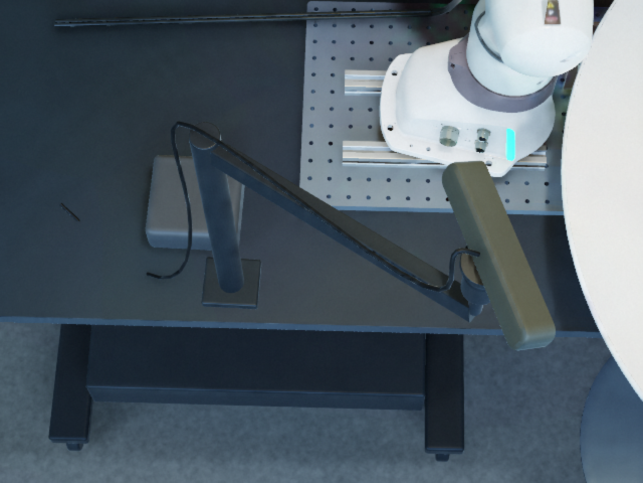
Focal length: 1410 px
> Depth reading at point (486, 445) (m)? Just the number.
2.60
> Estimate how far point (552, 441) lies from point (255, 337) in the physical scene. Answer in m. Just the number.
0.59
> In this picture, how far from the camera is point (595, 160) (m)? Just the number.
1.61
